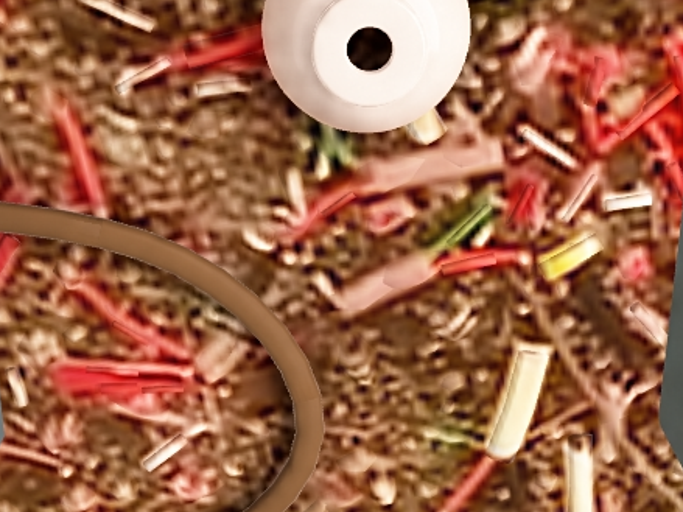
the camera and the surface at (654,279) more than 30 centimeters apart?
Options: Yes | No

No

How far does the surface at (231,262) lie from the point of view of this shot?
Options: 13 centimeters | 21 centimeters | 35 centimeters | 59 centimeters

21 centimeters

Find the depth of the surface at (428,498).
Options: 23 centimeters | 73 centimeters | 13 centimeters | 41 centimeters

23 centimeters

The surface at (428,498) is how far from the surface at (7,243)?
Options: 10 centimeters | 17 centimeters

10 centimeters

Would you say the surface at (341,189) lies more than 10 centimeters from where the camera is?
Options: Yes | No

Yes

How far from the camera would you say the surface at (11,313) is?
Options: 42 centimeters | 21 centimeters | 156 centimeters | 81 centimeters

21 centimeters

